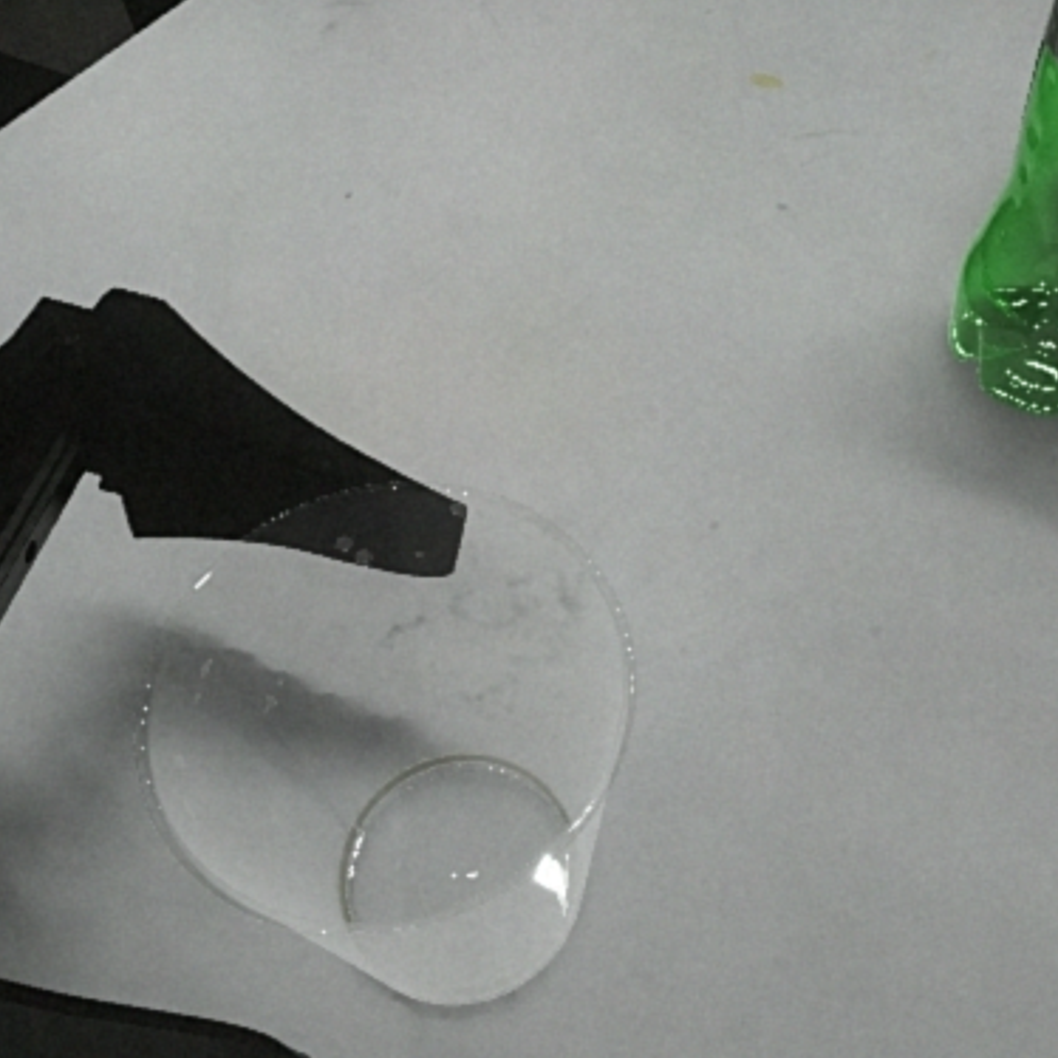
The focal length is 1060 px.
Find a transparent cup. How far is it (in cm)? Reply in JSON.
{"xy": [428, 830], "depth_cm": 24.0}
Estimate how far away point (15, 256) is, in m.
0.370
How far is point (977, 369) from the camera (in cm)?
31.9
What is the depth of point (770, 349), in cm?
32.7
